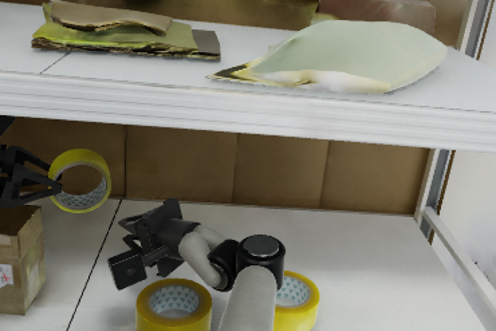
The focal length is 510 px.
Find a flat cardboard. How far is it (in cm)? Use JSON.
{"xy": [153, 23], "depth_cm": 76.4}
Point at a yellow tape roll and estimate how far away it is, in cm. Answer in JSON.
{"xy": [62, 165], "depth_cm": 80.0}
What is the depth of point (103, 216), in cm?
111.5
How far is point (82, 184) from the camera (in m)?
1.190
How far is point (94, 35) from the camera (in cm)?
71.4
